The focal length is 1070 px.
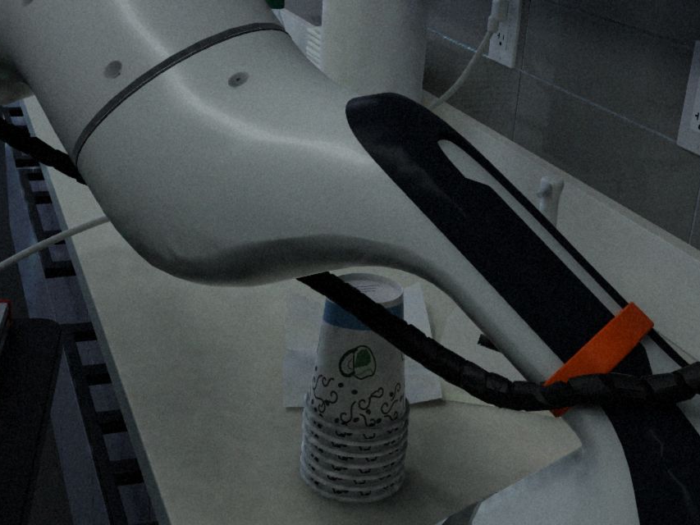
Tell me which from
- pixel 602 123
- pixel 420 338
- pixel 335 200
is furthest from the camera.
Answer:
pixel 602 123

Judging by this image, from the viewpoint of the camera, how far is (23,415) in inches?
39.67

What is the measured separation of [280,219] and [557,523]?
0.501ft

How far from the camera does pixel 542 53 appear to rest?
1421 millimetres

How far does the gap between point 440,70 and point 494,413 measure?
33.00 inches

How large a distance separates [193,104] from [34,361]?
0.759 m

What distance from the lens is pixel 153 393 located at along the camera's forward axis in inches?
39.39

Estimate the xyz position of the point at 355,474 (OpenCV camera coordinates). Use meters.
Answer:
(0.005, 0.169, 0.853)

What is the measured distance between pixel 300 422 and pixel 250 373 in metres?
0.101

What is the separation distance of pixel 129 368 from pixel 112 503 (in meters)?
0.138

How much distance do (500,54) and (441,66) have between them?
0.208 metres

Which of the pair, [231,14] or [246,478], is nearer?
[231,14]

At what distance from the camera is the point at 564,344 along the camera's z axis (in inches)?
14.93

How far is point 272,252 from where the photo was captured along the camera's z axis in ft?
1.370

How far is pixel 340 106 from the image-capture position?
41.9 centimetres

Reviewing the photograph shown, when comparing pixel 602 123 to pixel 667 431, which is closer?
pixel 667 431

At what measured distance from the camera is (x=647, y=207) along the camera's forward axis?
48.56 inches

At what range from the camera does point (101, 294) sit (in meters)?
1.195

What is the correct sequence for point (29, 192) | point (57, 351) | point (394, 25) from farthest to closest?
1. point (29, 192)
2. point (394, 25)
3. point (57, 351)

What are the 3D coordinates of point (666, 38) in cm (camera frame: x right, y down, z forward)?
(34.9, -24.6, 118.0)

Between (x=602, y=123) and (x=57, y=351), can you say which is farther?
(x=602, y=123)

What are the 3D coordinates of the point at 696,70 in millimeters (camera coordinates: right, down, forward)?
(364, -202, 1128)

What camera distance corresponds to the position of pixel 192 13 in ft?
1.396
